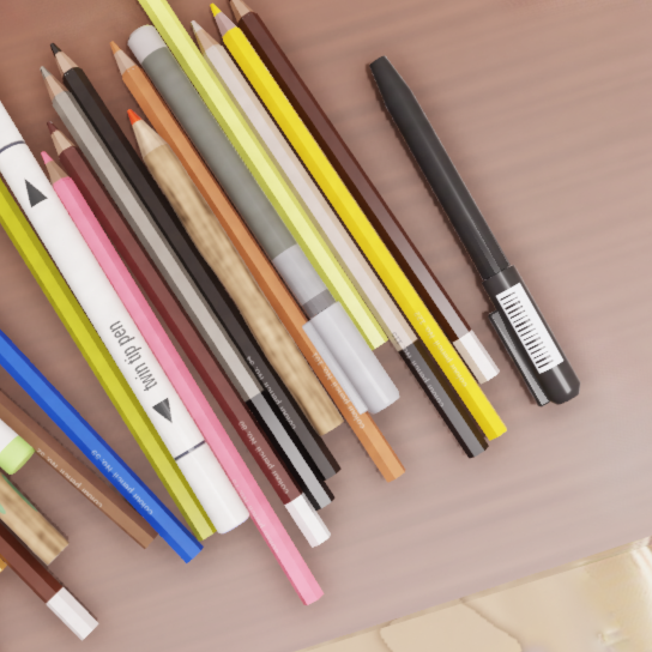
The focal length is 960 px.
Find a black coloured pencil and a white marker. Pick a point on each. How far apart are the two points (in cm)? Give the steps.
Black coloured pencil: pixel (68, 73), depth: about 30.3 cm
White marker: pixel (98, 302), depth: about 29.7 cm
Difference across the image: about 7.3 cm
Depth difference = 30.3 - 29.7 = 0.6 cm
Straight-line distance = sqrt(difference across the image^2 + depth difference^2) = sqrt(7.3^2 + 0.6^2) = 7.3 cm
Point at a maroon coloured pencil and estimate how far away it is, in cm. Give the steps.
Location: (193, 340)
Edges: (48, 121), (322, 541)
Size in pixels = sqrt((322 - 48)^2 + (541 - 121)^2) = 501 px
True size: about 15.9 cm
Distance from the camera = focal length * true size / size in pixels = 960 * 15.9 / 501 = 30.5 cm
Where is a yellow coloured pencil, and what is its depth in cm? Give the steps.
Location: (265, 86)
Edges: (211, 3), (499, 436)
Size in pixels = sqrt((499 - 211)^2 + (436 - 3)^2) = 520 px
True size: about 16.6 cm
Distance from the camera = focal length * true size / size in pixels = 960 * 16.6 / 520 = 30.6 cm
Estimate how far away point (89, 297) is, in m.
0.298
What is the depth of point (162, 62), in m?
0.301
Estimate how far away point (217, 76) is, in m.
0.307
